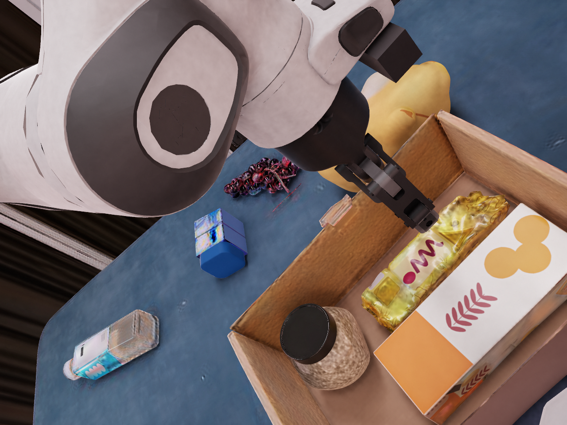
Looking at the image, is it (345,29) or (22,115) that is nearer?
(22,115)

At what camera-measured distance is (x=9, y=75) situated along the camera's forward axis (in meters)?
0.31

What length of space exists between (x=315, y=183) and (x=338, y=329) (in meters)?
0.30

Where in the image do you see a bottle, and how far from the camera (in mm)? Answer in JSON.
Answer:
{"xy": [114, 350], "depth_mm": 812}

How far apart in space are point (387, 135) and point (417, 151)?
5.9 cm

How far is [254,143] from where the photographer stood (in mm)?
345

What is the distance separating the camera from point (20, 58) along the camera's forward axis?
101.5cm

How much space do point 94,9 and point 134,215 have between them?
0.10 metres

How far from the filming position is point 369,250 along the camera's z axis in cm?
62.5

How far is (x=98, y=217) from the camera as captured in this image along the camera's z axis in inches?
53.15

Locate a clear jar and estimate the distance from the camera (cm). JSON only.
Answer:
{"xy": [337, 371], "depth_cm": 53.1}

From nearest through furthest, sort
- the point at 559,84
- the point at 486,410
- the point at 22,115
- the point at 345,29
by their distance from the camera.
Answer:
the point at 22,115
the point at 345,29
the point at 486,410
the point at 559,84

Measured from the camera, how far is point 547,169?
1.465 ft

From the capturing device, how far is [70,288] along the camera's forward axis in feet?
4.52

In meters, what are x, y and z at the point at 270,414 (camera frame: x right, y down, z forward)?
(-0.013, 0.208, 0.501)

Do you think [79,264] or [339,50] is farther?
[79,264]

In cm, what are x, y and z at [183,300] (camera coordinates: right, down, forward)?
(-17.5, 15.4, 84.6)

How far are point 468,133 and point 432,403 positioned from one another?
27.8 cm

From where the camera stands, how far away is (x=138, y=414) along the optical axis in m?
0.78
